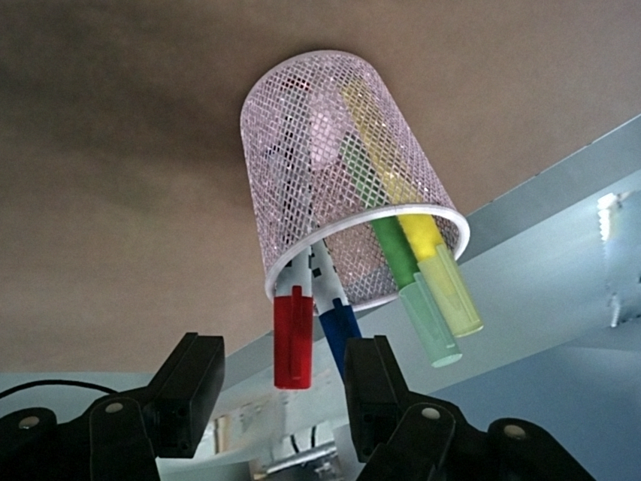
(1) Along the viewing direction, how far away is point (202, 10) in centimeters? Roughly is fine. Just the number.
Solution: 17
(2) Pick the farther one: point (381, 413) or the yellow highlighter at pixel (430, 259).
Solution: yellow highlighter at pixel (430, 259)
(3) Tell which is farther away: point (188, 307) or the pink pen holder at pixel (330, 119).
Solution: point (188, 307)
